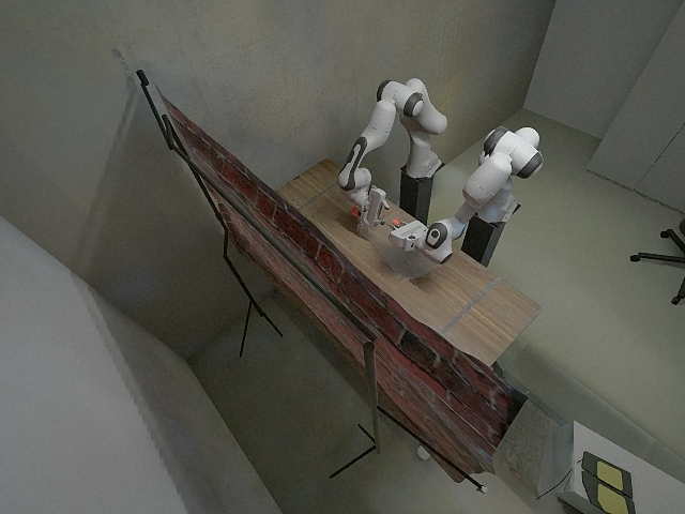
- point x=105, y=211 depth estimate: 1.55 metres
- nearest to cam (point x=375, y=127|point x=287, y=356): point x=375, y=127
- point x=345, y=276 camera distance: 0.84 metres
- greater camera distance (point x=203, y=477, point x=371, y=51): point x=371, y=51
